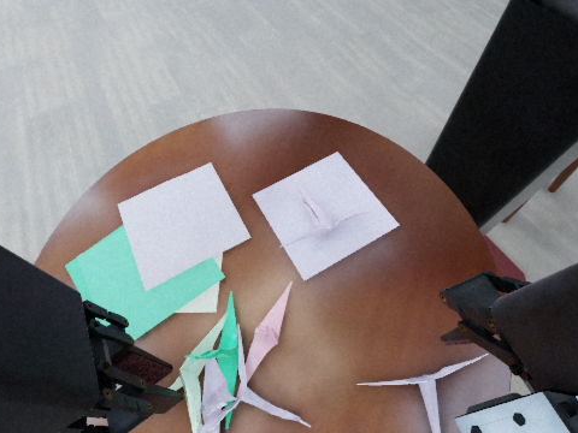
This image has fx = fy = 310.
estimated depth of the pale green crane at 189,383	0.316 metres
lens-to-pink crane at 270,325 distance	0.348 metres
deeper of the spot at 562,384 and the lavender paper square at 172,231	The lavender paper square at 172,231
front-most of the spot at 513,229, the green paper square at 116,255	The green paper square at 116,255
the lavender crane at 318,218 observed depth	0.394 metres
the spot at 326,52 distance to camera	1.496 metres
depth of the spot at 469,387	0.312 metres
